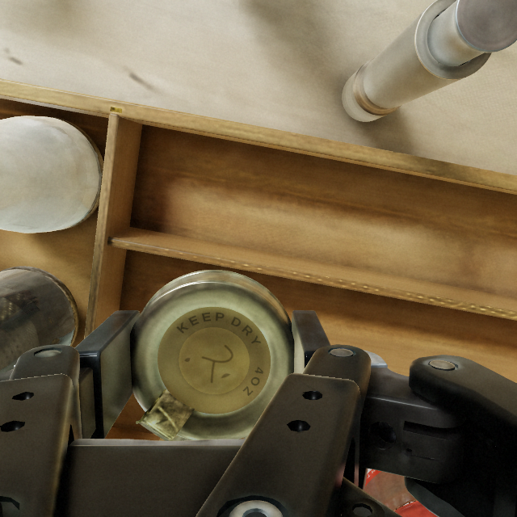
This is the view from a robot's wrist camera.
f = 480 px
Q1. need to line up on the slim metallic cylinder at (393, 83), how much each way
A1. The offset is 6.4 centimetres right and 8.4 centimetres up.

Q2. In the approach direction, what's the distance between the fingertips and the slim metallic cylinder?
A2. I'd say 4.7 centimetres.

